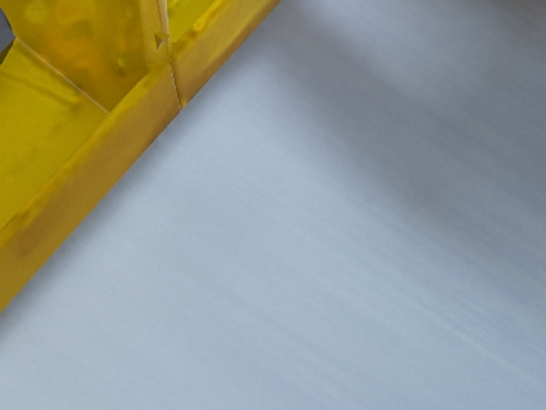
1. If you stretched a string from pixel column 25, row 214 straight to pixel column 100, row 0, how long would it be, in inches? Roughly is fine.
~3 inches
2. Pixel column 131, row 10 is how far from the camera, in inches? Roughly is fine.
~21 inches
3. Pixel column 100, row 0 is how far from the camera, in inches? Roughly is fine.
~21 inches
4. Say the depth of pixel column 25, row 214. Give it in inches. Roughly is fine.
~20 inches
